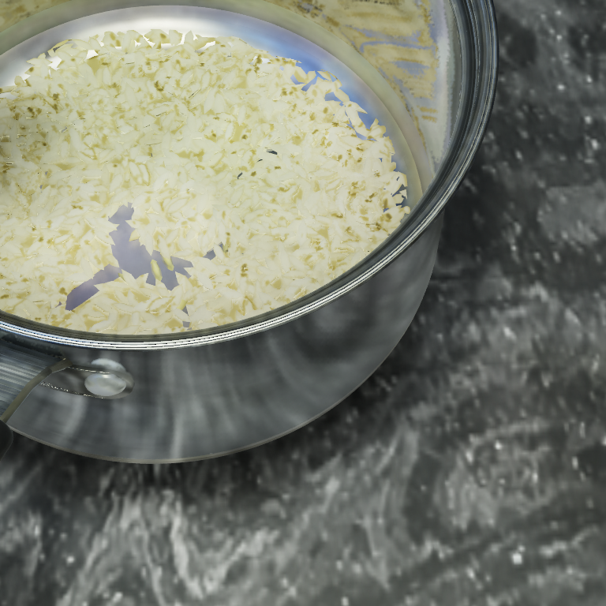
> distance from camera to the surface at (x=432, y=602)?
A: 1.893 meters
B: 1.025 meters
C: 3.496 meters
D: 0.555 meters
D
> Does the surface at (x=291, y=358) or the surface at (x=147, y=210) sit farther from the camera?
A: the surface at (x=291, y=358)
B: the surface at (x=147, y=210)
B
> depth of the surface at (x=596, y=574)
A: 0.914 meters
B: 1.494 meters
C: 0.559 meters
C
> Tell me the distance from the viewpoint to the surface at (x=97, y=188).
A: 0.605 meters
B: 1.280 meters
A
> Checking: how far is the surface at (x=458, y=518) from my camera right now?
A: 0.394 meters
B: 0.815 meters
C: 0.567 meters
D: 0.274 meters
C
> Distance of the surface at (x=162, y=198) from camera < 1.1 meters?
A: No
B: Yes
B
